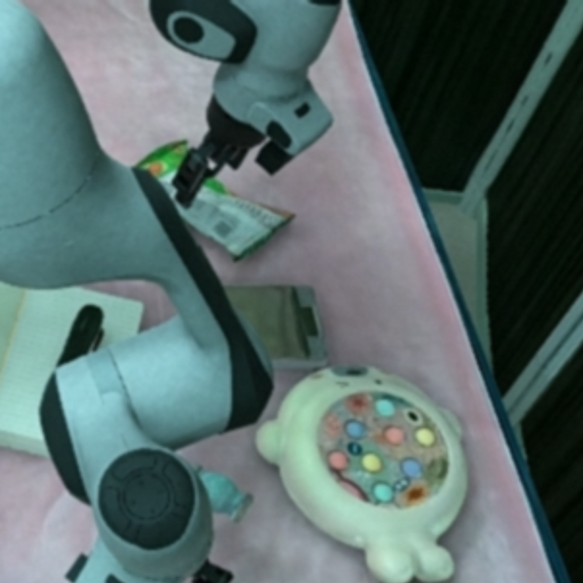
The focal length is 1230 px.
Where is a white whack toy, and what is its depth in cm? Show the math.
Position in the image: (358, 473)
Endpoints: (291, 388), (449, 526)
Apparent size = sqrt((449 - 291)^2 + (526 - 388)^2) = 210 px
Actual size: about 22.4 cm
Distance from the camera = focal length * actual size / apparent size = 1230 * 22.4 / 210 = 131.2 cm
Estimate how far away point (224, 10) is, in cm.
116.6
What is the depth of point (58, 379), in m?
0.932
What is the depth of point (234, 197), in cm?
150.5
